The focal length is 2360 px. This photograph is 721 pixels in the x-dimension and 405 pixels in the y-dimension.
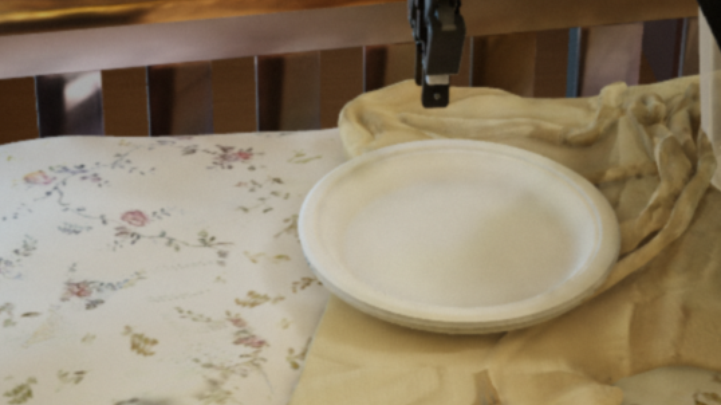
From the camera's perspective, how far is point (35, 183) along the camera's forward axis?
6.555ft

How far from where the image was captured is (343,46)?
212.9cm

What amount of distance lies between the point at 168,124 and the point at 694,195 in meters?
0.51

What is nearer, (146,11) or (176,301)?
(176,301)

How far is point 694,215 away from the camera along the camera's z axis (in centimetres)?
192.6

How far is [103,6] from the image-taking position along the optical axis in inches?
80.08

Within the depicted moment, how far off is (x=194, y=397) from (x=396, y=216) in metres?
0.28

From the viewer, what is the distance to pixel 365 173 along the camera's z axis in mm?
1940

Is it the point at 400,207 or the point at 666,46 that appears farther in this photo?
the point at 666,46

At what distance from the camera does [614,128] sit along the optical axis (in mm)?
2010

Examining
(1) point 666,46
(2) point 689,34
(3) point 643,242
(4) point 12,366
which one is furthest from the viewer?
(1) point 666,46

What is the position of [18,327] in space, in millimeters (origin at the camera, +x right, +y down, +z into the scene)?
(-261, 96, 1798)

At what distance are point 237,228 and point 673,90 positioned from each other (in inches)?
16.62

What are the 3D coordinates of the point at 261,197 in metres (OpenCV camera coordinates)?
(-0.082, -0.004, 1.971)

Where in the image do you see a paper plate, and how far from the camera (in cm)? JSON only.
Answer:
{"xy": [373, 215], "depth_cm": 191.9}

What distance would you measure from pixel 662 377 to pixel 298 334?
0.921 feet

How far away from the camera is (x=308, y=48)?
2124mm

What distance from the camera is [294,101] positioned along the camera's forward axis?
2.15 metres
